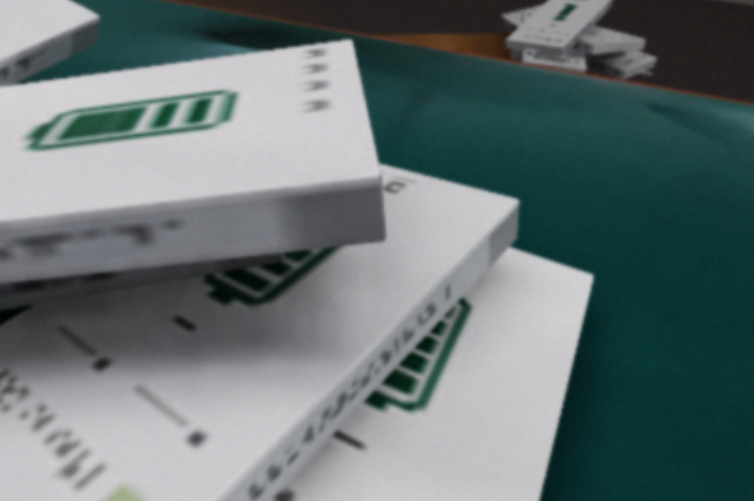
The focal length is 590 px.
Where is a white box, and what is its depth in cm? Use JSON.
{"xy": [595, 45], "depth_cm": 73.8}
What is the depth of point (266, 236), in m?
0.100
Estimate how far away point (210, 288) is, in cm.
14.3
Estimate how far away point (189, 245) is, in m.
0.101
